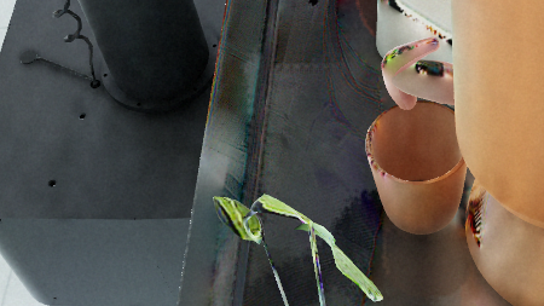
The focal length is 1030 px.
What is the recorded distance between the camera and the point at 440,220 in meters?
0.783

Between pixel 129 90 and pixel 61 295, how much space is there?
379mm

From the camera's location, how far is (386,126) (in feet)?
2.559

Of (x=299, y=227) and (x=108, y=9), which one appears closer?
(x=299, y=227)

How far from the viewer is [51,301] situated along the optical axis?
5.710 ft

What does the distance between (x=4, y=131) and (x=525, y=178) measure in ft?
3.761

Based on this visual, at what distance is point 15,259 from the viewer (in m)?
1.632

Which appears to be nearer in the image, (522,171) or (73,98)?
(522,171)

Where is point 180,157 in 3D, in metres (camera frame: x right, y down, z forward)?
(-0.136, 0.007, 1.538)

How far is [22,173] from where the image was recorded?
1.570 m

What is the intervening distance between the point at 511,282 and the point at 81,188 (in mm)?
918

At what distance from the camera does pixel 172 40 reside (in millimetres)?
1516

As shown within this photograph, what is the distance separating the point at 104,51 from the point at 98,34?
41 mm

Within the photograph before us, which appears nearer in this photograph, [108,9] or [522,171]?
[522,171]

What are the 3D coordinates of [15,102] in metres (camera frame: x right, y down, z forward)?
(-0.411, -0.081, 1.659)

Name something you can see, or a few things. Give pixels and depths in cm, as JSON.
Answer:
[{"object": "green leaf", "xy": [249, 224], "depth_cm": 71.6}]

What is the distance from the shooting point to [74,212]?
4.958 feet

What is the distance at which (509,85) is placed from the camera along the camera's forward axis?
1.912ft
